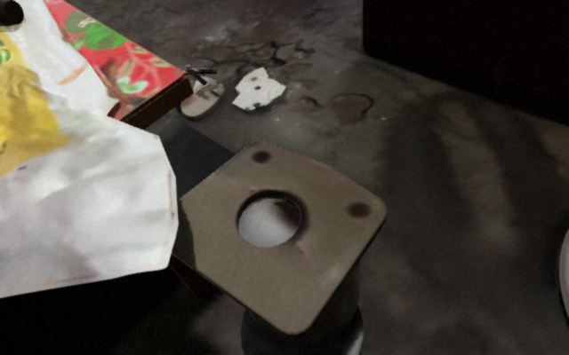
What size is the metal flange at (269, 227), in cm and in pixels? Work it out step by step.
Physical size ≈ 10.6 cm
Endpoints: (225, 293), (316, 161)
Size in pixels = √((316 − 225)² + (293 − 161)²) = 160 px
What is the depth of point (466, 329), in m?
0.52
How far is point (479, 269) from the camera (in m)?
0.56
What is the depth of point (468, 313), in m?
0.53
